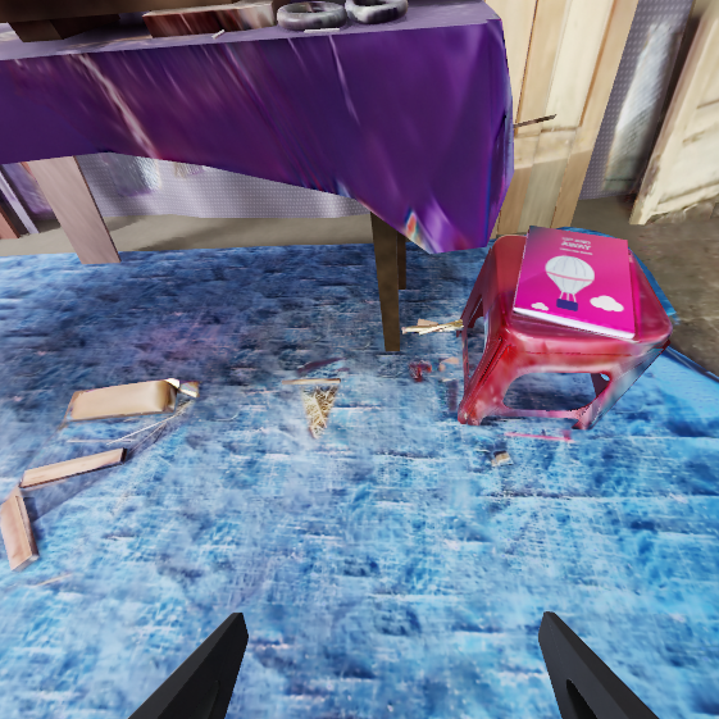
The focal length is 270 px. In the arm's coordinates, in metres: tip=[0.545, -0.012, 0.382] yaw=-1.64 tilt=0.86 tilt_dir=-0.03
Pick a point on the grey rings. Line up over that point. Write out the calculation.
Grey rings: at (304, 17)
Spot straight below the gripper: (404, 565)
Gap right in the picture: about -0.068 m
Gap up in the picture: about 0.391 m
Picture right, in the arm's axes = (cos(yaw), sin(yaw)) = (cos(-1.64), sin(-1.64)) = (-0.069, -0.998)
Picture up, in the arm's axes = (-sin(yaw), cos(yaw)) = (0.998, -0.069)
Move = gap right * picture right + gap up * picture up = -0.068 * (-0.069, -0.998) + 0.391 * (0.998, -0.069) = (0.395, 0.041) m
Goal = tip + move = (0.545, -0.012) + (0.395, 0.041) = (0.940, 0.029) m
Length of the move = sqrt(0.395^2 + 0.041^2) = 0.397 m
Lined up already (within 0.02 m)? 0.397 >= 0.02, so no
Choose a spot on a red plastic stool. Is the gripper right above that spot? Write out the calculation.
Red plastic stool: at (546, 349)
Spot straight below the gripper: (404, 565)
Gap right in the picture: about 0.225 m
Gap up in the picture: about 0.290 m
Picture right, in the arm's axes = (cos(yaw), sin(yaw)) = (cos(-1.64), sin(-1.64)) = (-0.069, -0.998)
Picture up, in the arm's axes = (-sin(yaw), cos(yaw)) = (0.998, -0.069)
Move = gap right * picture right + gap up * picture up = 0.225 * (-0.069, -0.998) + 0.290 * (0.998, -0.069) = (0.274, -0.245) m
Goal = tip + move = (0.545, -0.012) + (0.274, -0.245) = (0.819, -0.257) m
Length of the move = sqrt(0.274^2 + (-0.245)^2) = 0.368 m
Lined up (within 0.02 m)? 0.368 >= 0.02, so no
